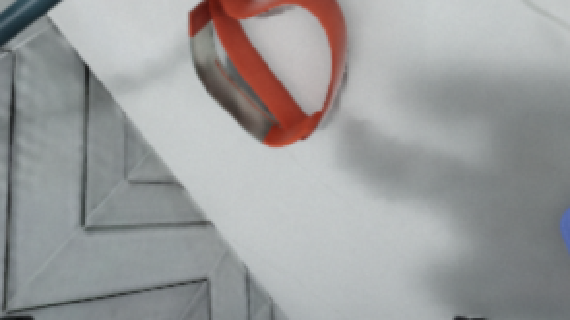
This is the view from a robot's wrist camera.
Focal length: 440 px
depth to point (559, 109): 24.9 cm
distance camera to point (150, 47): 34.9 cm
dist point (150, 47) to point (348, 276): 28.9 cm
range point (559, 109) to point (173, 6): 24.9 cm
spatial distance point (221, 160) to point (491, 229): 22.7 cm
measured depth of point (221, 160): 41.2 cm
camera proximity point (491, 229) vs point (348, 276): point (491, 229)
